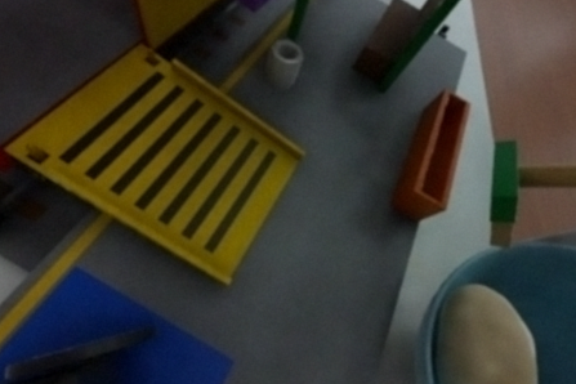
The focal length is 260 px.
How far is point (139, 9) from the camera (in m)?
0.144
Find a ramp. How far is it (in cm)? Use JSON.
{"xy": [220, 186], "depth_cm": 15.1}
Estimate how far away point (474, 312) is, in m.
0.124
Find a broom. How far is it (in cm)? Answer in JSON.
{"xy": [501, 228], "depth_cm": 10.8}
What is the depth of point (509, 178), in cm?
10.4
